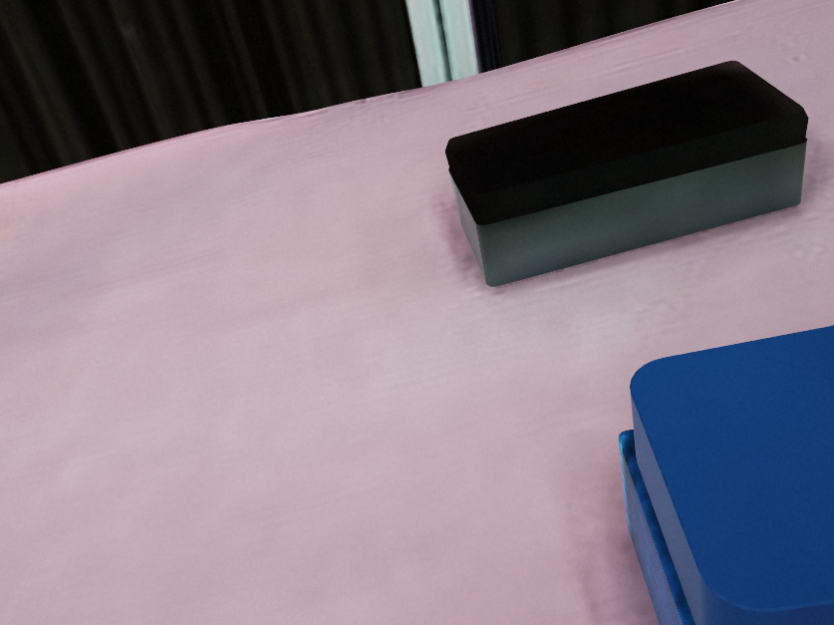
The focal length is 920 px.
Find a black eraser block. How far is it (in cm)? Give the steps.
Location: (606, 149)
Opposite edges: (459, 215), (807, 120)
Apparent size = √((807 − 459)² + (215 − 120)²) = 361 px
Physical size ≈ 11.6 cm
Distance = focal length × physical size / apparent size = 920 × 11.6 / 361 = 29.6 cm
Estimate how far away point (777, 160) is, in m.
0.306
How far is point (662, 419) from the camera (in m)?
0.185
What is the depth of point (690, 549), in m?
0.162
